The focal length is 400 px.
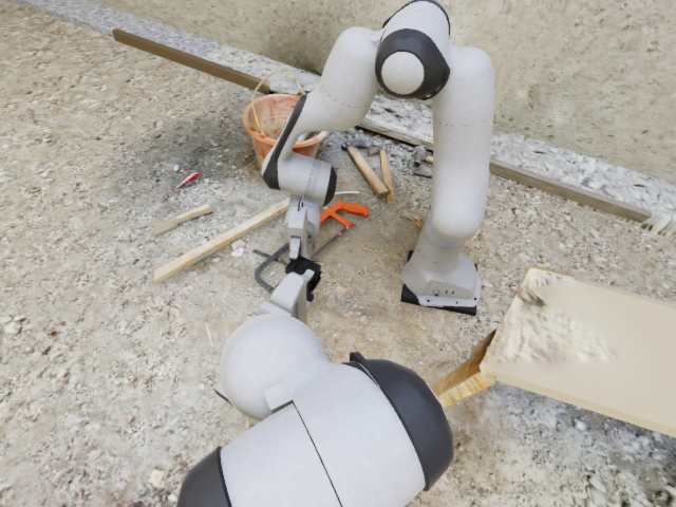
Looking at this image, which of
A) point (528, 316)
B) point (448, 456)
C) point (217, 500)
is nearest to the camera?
point (217, 500)

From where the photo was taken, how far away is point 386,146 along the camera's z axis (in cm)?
150.9

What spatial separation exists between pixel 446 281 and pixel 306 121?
536 mm

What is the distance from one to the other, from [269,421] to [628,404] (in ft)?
1.65

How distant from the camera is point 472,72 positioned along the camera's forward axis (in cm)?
64.7

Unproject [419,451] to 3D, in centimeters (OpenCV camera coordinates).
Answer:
(5.9, 14.2, 28.4)

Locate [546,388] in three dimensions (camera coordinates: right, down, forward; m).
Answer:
(0.286, 0.184, 0.544)

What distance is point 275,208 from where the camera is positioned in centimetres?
127.1

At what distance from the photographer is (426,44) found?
0.59m

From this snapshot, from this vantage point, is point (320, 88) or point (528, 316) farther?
point (320, 88)

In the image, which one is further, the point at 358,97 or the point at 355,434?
the point at 358,97

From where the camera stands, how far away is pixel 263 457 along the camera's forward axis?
0.28 meters

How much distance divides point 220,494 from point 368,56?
2.171 feet

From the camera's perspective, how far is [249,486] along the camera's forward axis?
0.26 m

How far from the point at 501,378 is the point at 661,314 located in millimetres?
270

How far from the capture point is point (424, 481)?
29.4cm

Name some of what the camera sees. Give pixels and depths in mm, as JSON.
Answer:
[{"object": "orange handled hacksaw", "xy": [331, 213], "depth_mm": 1278}, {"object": "wooden stick", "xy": [202, 249], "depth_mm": 1151}]

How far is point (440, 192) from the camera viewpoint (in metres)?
0.80
